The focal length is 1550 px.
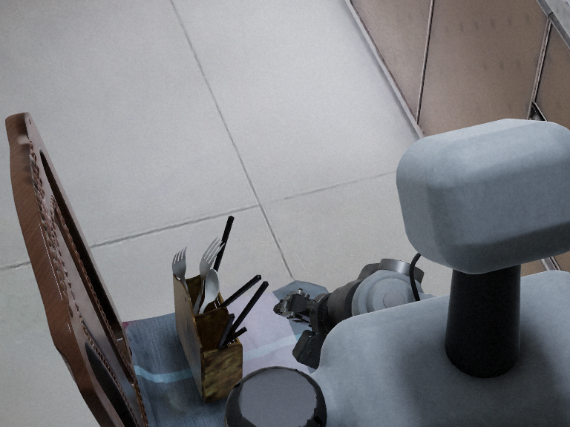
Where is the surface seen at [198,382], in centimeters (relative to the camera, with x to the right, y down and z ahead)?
(-13.1, 25.8, 235.2)

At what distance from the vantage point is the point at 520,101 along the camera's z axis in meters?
2.70

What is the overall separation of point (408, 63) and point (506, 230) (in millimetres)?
1932

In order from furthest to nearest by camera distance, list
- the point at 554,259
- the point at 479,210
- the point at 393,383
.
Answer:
the point at 554,259 > the point at 393,383 > the point at 479,210

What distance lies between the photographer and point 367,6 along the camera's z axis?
3386 mm

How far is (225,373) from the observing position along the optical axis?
91.57 inches

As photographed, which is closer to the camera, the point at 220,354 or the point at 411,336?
the point at 411,336

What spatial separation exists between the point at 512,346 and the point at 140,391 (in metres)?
0.99

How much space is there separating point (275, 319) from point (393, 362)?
965 millimetres

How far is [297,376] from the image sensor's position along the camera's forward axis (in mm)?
1514

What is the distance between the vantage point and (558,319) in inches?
60.76

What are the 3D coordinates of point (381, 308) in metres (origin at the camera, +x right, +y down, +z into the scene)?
(0.118, 0.117, 1.898)

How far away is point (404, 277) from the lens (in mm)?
1927

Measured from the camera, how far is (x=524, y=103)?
8.816 ft

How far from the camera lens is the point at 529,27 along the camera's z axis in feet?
8.50

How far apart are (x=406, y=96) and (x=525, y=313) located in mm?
1769

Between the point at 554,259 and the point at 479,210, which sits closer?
the point at 479,210
